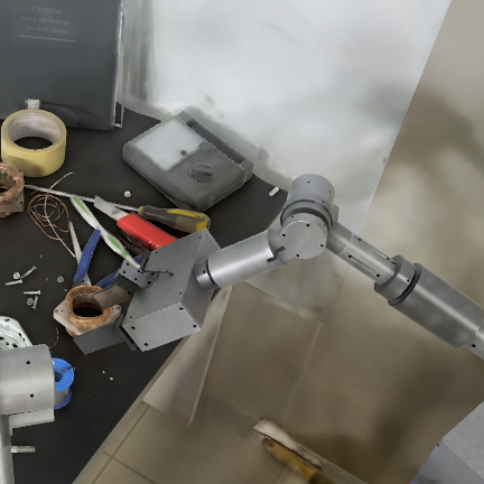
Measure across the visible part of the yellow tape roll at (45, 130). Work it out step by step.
Physical size ≈ 10.8 cm
Opposite edges: (33, 108), (33, 176)
Size in the image = 176 − 108 = 68 px
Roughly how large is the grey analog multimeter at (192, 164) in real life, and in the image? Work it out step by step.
Physical size ≈ 16.2 cm
Opposite edges: (151, 128), (227, 195)
Size in the image = √((227 − 151)² + (195 − 128)²) = 101 px
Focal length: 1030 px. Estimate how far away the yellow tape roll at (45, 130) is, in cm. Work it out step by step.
Depth = focal length × physical size / size in the image = 1030 × 10.8 / 68 = 163.6 cm
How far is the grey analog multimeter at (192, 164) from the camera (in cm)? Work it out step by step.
Depth = focal length × physical size / size in the image = 1030 × 16.2 / 101 = 165.2 cm
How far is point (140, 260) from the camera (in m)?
1.48
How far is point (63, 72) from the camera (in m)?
1.59
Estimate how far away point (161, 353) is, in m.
1.39
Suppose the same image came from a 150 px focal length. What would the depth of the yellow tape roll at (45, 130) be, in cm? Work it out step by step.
Depth = focal length × physical size / size in the image = 150 × 10.8 / 68 = 23.8 cm
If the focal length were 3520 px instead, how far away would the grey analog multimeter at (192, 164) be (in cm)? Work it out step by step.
Depth = focal length × physical size / size in the image = 3520 × 16.2 / 101 = 564.6 cm
